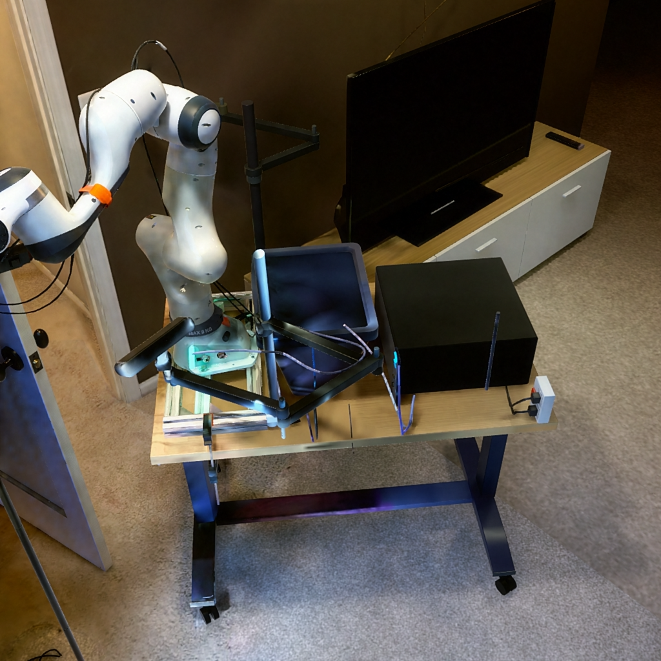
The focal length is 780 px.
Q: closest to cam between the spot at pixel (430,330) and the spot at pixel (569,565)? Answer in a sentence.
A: The spot at pixel (430,330) is nearer.
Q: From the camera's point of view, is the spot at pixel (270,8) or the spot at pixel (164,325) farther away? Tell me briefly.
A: The spot at pixel (270,8), I'd say.
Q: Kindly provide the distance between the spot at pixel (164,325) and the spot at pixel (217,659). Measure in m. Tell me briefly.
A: Around 0.96 metres, point to point.
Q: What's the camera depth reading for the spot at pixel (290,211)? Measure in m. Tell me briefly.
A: Close to 3.08 metres.
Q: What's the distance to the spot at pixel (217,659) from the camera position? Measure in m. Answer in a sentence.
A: I'd say 2.21 metres.
